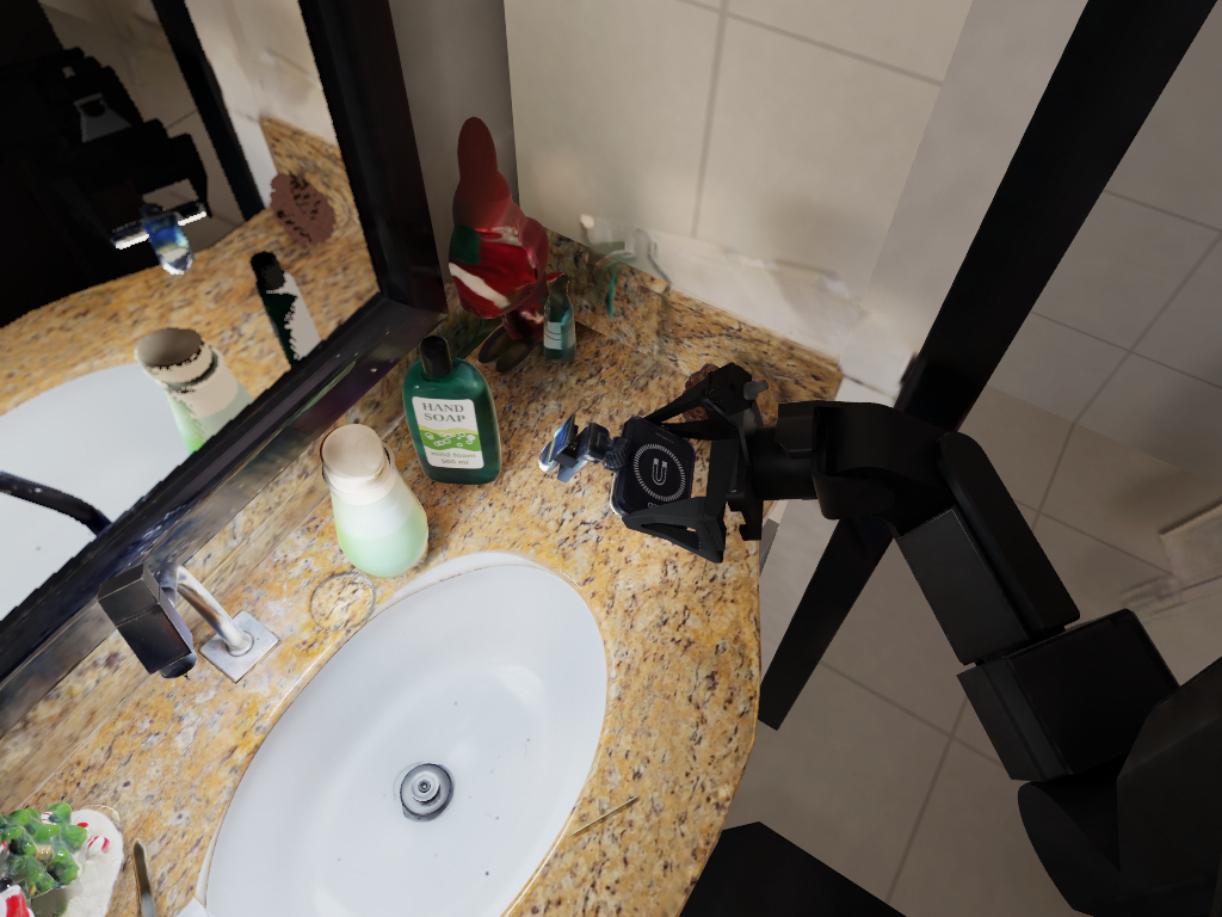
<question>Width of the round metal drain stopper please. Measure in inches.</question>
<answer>1.9 inches</answer>
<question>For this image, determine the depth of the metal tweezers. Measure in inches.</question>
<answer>23.2 inches</answer>
